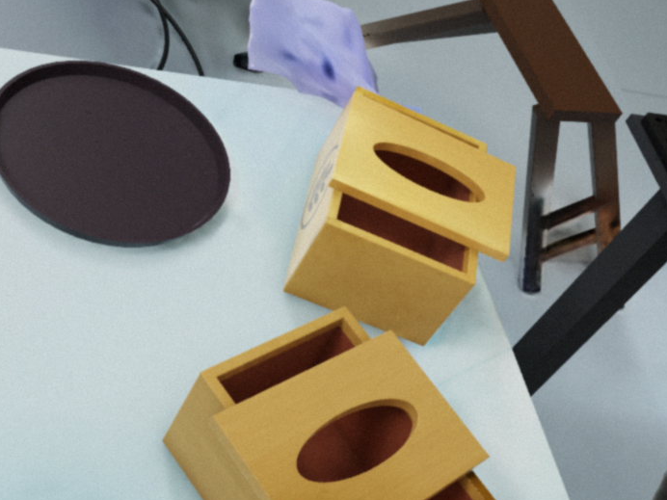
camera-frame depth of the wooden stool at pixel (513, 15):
178 centimetres
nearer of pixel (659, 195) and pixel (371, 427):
pixel (371, 427)
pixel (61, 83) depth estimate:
82 centimetres
